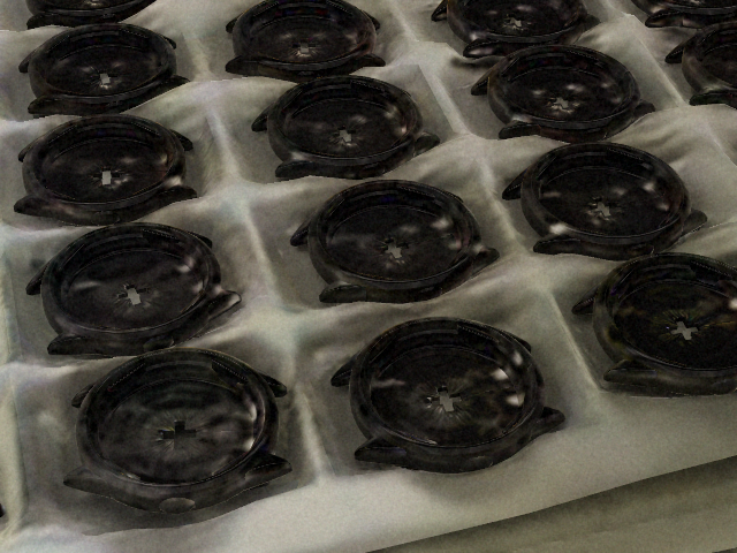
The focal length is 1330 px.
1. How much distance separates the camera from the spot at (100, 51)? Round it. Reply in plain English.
The depth of the spot at (100, 51) is 17 inches.
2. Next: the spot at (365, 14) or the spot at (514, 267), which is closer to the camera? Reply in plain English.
The spot at (365, 14) and the spot at (514, 267) differ in depth, and the closer of them is the spot at (514, 267).
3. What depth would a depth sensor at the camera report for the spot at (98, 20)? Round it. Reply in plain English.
In this image, the depth of the spot at (98, 20) is roughly 17 inches.
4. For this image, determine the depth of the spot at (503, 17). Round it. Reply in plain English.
Along the camera's viewing axis, the spot at (503, 17) is 18 inches out.
